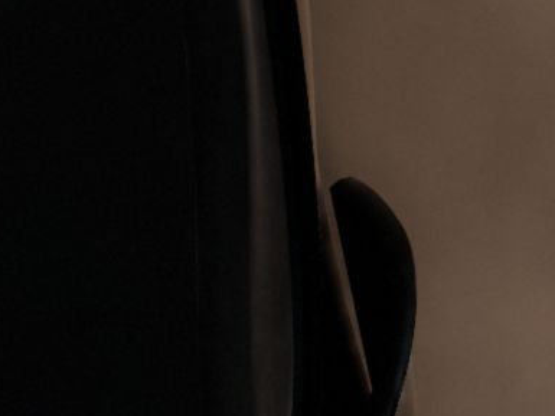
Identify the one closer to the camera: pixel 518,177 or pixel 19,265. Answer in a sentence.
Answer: From the camera's viewpoint, the closer of pixel 518,177 and pixel 19,265 is pixel 19,265.
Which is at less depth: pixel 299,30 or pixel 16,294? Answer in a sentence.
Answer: Pixel 299,30 and pixel 16,294 differ in depth, and the closer of them is pixel 299,30.
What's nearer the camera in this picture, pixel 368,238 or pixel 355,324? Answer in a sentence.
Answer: Checking pixel 368,238 against pixel 355,324, the one with less depth is pixel 368,238.
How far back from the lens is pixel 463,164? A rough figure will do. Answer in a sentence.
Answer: The estimated depth of pixel 463,164 from the camera is 20 centimeters.
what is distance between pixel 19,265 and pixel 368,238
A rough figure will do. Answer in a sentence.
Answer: The distance from pixel 19,265 to pixel 368,238 is 4 centimeters.
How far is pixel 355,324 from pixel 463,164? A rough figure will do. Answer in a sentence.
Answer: The segment joining pixel 355,324 and pixel 463,164 has a length of 2 centimeters.
